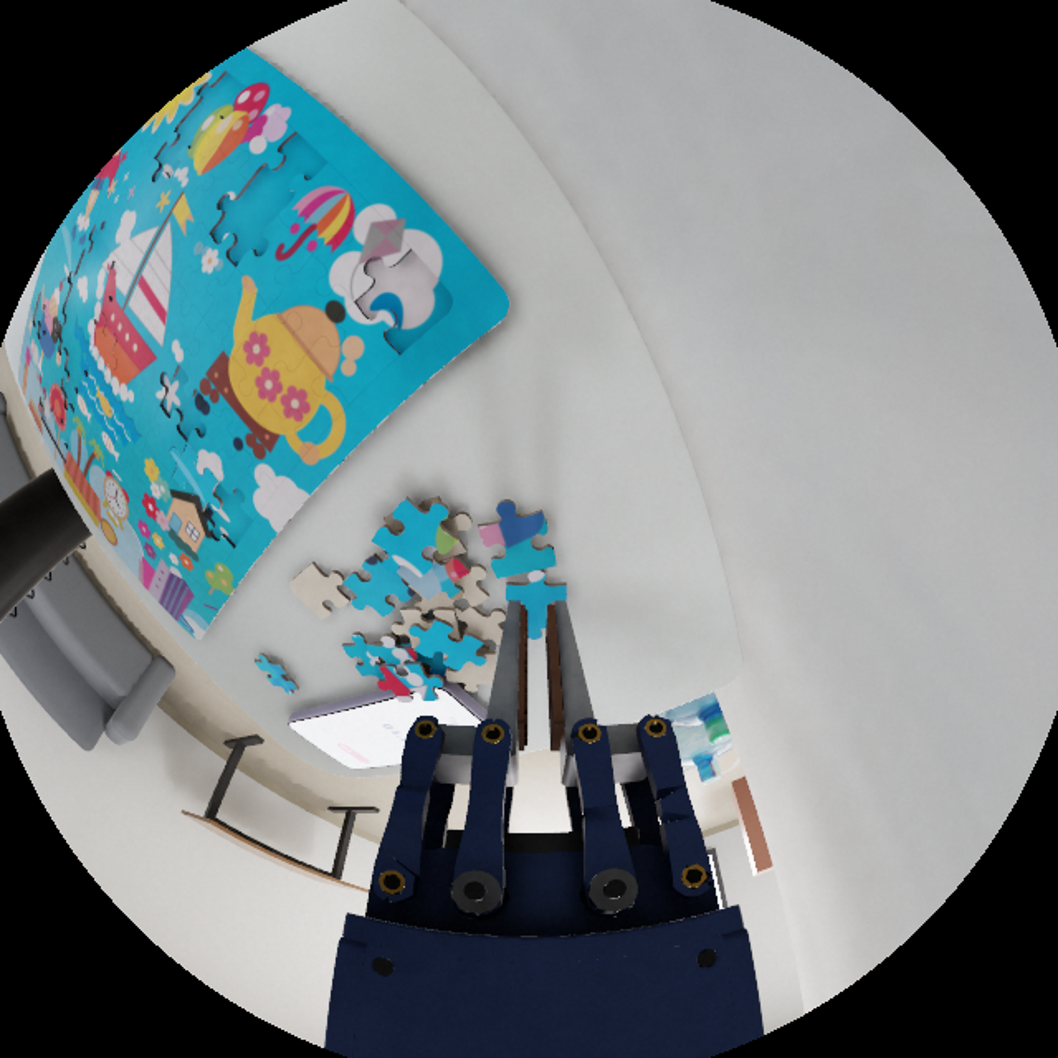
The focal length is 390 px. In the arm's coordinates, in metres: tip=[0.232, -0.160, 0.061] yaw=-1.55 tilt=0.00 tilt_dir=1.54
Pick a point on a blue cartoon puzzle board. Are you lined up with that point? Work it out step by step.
Blue cartoon puzzle board: at (252, 230)
Where the gripper would land: (536, 586)
Gap right in the picture ≈ -0.112 m
Gap up in the picture ≈ 0.165 m
Picture right, in the arm's axes = (cos(yaw), sin(yaw)) = (cos(-1.55), sin(-1.55)) = (0.021, -1.000)
Picture up, in the arm's axes = (-sin(yaw), cos(yaw)) = (1.000, 0.021)
Move = gap right · picture right + gap up · picture up = -0.112 · (0.021, -1.000) + 0.165 · (1.000, 0.021) = (0.163, 0.115) m
Goal = tip + move = (0.232, -0.160) + (0.163, 0.115) = (0.395, -0.045) m
Length of the move = √(0.163² + 0.115²) = 0.199 m
Lined up (within 0.02 m)? 0.199 ≥ 0.02, so no
